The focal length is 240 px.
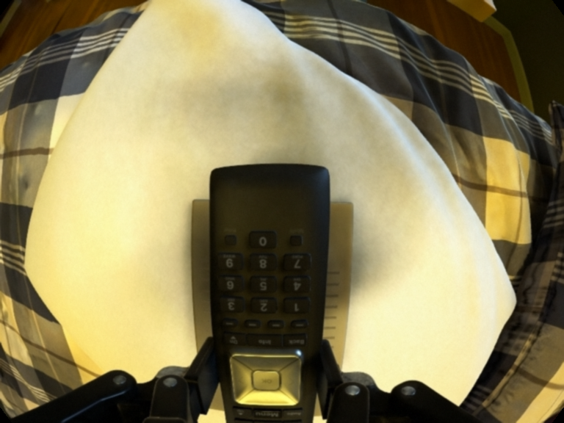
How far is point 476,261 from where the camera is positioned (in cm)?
16.5

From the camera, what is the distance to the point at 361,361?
0.149m

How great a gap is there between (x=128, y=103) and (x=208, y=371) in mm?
199

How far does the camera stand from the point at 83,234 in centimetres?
15.1

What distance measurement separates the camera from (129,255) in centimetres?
15.0

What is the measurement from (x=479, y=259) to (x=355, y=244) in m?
0.145

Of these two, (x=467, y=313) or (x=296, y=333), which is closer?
(x=296, y=333)

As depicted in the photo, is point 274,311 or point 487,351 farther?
point 487,351

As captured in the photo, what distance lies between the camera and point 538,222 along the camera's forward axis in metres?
0.241

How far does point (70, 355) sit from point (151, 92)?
0.382 metres

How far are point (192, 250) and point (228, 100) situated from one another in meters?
0.109

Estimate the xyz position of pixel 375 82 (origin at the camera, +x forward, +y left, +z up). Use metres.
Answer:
(0.205, -0.096, 0.132)

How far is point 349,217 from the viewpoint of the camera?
14.5 centimetres

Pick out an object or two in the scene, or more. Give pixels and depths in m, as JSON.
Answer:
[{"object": "black remote", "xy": [261, 336], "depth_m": 0.089}]

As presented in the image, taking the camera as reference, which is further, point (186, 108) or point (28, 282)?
point (28, 282)

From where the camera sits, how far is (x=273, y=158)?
0.505 ft

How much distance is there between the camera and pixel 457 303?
0.513ft

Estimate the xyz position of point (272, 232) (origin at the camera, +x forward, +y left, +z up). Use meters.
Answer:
(0.089, 0.003, -0.008)
